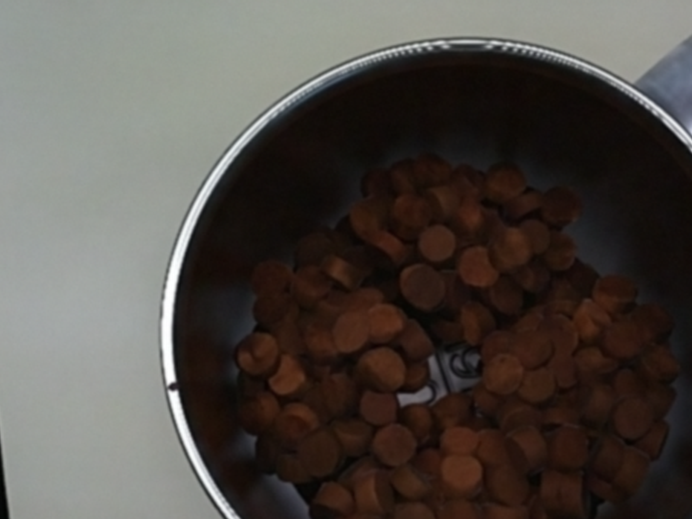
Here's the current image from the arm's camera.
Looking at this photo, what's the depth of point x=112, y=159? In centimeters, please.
23.9
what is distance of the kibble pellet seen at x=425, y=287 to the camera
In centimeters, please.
18.1
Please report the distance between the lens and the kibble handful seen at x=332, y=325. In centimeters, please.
18.2
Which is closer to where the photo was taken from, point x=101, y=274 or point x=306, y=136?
point x=306, y=136
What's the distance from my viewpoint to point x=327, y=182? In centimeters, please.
19.1
